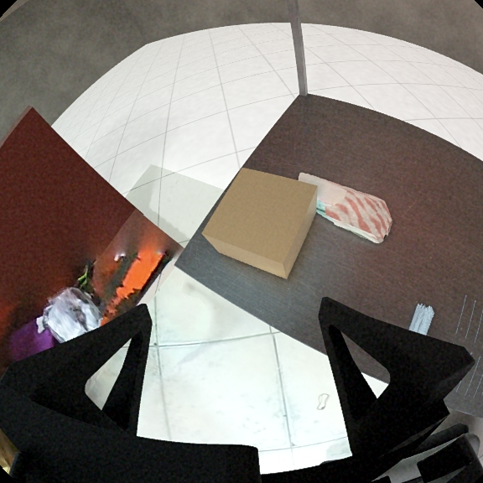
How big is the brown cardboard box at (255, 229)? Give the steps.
Actual size ≈ 23.1 cm
Edge pixels: (243, 261), (277, 175)
Apparent size = √((277 - 243)² + (261 - 175)²) = 92 px
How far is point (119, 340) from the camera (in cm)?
7.4
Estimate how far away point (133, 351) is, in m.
0.089
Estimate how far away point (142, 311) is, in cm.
9.9
